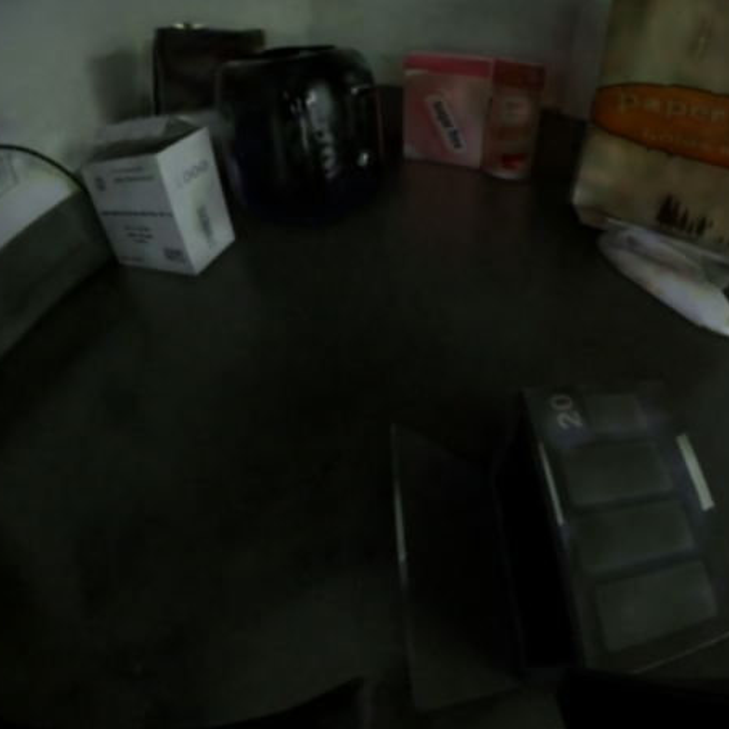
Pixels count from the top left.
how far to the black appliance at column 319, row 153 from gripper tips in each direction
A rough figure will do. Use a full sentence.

Relative to the jaws and in their own frame, the black appliance at column 319, row 153 is 4in left, 9in up and 14in forward.

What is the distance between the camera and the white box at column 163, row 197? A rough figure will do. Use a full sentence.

The white box at column 163, row 197 has a depth from the camera of 12in.

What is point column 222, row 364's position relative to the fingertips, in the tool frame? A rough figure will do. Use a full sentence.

To bring the fingertips to point column 222, row 364, the gripper must move 6in left, 1in up and 10in forward.

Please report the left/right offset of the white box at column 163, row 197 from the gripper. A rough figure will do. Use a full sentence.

Lining my fingers up with the white box at column 163, row 197 takes a sideways move of 10in left.

